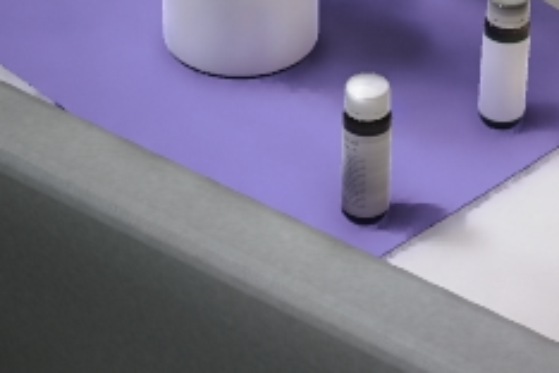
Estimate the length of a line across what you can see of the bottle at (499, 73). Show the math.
Physical span ≈ 2.4 cm
Edge pixels: (480, 72), (527, 75)
Apparent span = √((527 − 480)² + (75 − 72)²) = 47 px
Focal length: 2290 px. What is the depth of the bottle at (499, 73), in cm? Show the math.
Depth = focal length × physical span / apparent span = 2290 × 2.4 / 47 = 116.9 cm
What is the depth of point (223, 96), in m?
1.212
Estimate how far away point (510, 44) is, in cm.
116.8
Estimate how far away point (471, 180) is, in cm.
116.3
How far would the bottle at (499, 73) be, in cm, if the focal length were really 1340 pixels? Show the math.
Depth = focal length × physical span / apparent span = 1340 × 2.4 / 47 = 68.4 cm
